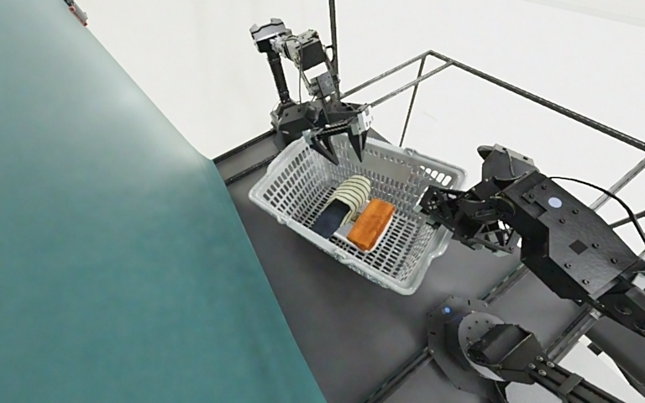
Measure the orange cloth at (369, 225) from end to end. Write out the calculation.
Actual size: about 15.6 cm
Endpoints: (356, 246), (385, 202)
Apparent size = sqrt((385 - 356)^2 + (246 - 202)^2) = 53 px
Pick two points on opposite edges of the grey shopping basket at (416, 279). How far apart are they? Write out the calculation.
Actual size: about 48.1 cm
Endpoints: (288, 146), (449, 243)
Apparent size = sqrt((449 - 288)^2 + (243 - 146)^2) = 188 px
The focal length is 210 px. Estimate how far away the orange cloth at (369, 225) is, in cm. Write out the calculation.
Depth = focal length * actual size / apparent size = 210 * 15.6 / 53 = 61.8 cm
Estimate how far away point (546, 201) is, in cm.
21.0
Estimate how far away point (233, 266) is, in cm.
53.6
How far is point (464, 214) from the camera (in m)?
0.32
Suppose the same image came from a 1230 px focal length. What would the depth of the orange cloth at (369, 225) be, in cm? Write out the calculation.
Depth = focal length * actual size / apparent size = 1230 * 15.6 / 53 = 362.0 cm
